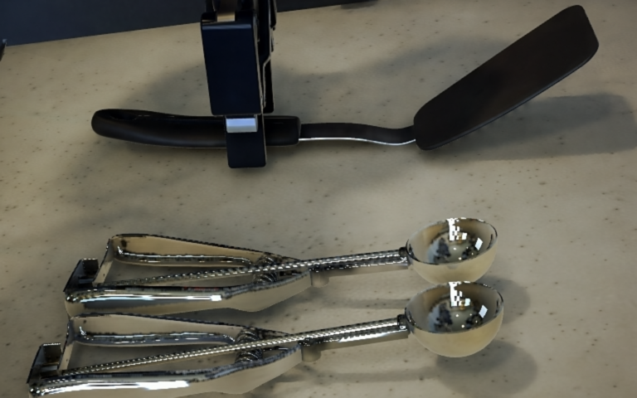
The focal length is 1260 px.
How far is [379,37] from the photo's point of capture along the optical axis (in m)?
0.89

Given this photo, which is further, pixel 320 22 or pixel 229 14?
pixel 320 22

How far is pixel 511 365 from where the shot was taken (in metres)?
0.56

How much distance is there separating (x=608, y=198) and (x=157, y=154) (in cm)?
26.4

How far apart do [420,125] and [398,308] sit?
0.18 meters

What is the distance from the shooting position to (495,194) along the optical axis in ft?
2.26

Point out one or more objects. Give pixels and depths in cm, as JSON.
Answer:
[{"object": "silver cookie scoop", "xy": [458, 329], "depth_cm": 55.1}, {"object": "spatula", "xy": [535, 65], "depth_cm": 71.8}]

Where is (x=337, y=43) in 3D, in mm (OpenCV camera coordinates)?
(14, -109, 887)

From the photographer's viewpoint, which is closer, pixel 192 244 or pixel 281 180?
pixel 192 244

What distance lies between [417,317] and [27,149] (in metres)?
0.32

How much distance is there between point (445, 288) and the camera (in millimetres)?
553

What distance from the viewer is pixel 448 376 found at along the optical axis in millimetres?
551

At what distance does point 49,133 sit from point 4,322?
0.21 meters

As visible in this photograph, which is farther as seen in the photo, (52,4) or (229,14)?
(52,4)

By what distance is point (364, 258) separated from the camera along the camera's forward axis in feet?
1.92

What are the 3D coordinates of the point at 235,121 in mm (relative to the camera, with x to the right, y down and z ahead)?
(-45, -43, 693)

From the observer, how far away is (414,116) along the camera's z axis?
77.8cm

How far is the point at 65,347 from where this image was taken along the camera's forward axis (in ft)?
1.84
